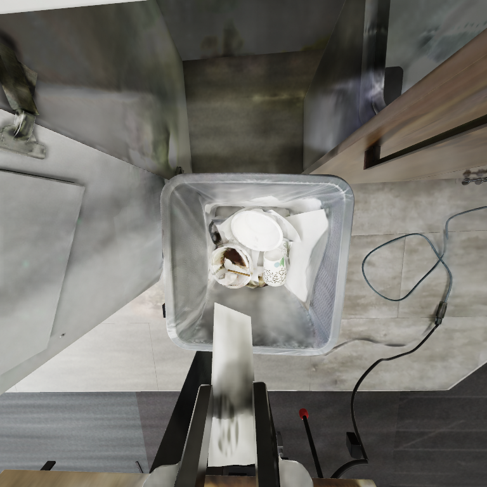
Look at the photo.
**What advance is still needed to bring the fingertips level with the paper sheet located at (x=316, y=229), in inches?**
14.2 inches.

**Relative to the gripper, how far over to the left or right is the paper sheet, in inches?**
Right 7.2 inches.

